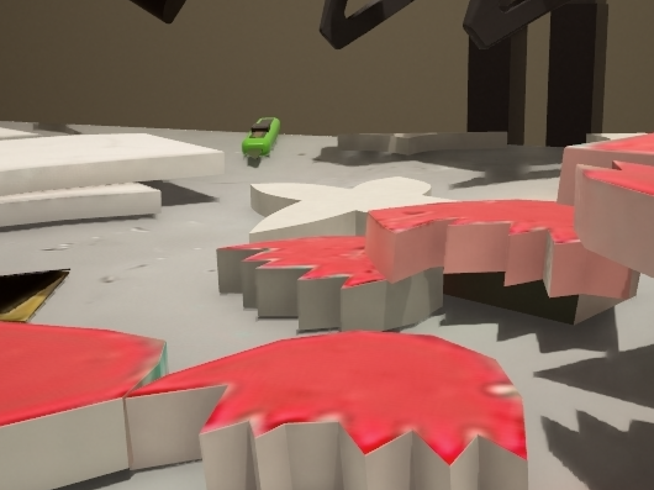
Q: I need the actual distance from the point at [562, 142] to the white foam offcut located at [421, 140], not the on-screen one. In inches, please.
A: Around 23.6 inches.
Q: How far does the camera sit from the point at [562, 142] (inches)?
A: Around 41.5 inches.
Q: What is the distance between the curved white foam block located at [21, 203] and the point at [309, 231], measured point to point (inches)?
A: Around 4.2 inches.
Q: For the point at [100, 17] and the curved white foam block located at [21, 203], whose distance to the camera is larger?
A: The point at [100, 17].
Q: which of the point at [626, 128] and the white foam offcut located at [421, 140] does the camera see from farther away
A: The point at [626, 128].
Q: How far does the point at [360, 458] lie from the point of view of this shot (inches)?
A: Around 4.7 inches.
